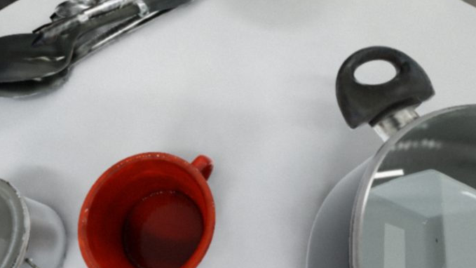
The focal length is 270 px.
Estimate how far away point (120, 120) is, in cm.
30.9
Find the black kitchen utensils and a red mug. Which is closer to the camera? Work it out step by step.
Black kitchen utensils: pixel (7, 68), depth: about 31.4 cm
Red mug: pixel (144, 255), depth: about 23.9 cm
Compare the depths: 23.9 < 31.4
Closer to the camera: red mug
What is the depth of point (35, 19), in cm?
39.0
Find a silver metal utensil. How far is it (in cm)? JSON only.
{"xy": [75, 6], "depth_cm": 38.3}
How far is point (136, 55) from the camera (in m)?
0.36
